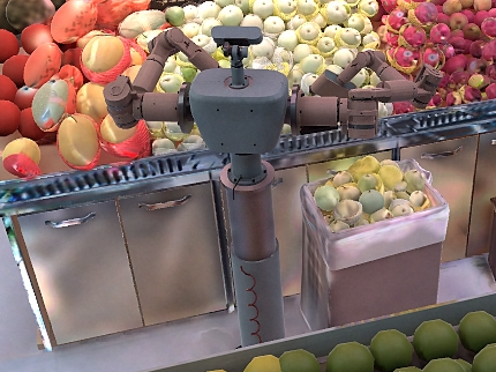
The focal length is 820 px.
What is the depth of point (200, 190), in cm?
335.2
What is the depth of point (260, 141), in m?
2.595
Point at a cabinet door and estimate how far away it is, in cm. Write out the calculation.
Position in the image: (185, 229)
Edges: (131, 261), (219, 245)
Apparent size = sqrt((219 - 131)^2 + (261 - 245)^2) = 89 px
Real size ≈ 36.9 cm
Depth = focal length * real size / apparent size = 820 * 36.9 / 89 = 340.0 cm
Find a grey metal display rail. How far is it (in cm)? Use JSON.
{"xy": [132, 166], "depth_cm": 321.9}
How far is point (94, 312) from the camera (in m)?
3.562
